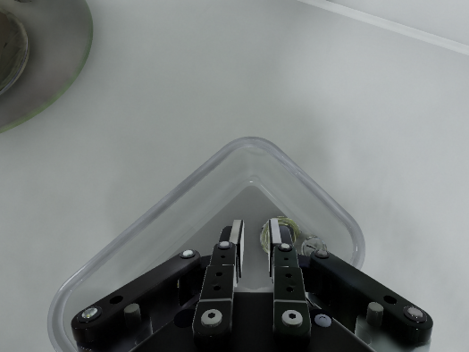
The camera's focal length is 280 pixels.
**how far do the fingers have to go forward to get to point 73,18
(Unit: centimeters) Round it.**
14

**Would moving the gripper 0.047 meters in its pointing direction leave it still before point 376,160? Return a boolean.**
True

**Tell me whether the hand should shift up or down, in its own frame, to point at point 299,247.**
down

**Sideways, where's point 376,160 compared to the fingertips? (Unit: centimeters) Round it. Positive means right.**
10

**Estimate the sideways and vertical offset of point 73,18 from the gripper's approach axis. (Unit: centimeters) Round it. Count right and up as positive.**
(-19, 17)

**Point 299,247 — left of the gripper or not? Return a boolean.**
False

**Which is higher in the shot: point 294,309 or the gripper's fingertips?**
The gripper's fingertips

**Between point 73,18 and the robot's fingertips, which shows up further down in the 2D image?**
The robot's fingertips

